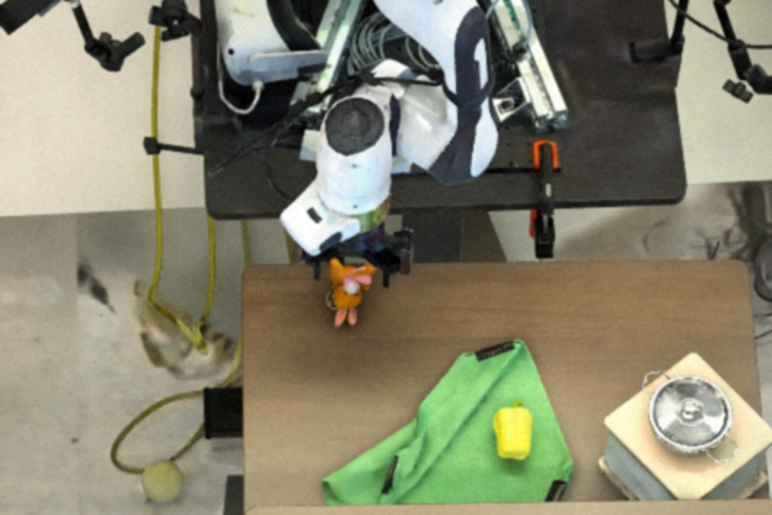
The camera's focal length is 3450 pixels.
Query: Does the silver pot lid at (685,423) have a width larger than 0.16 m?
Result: No.
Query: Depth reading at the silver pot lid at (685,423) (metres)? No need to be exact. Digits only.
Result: 4.0
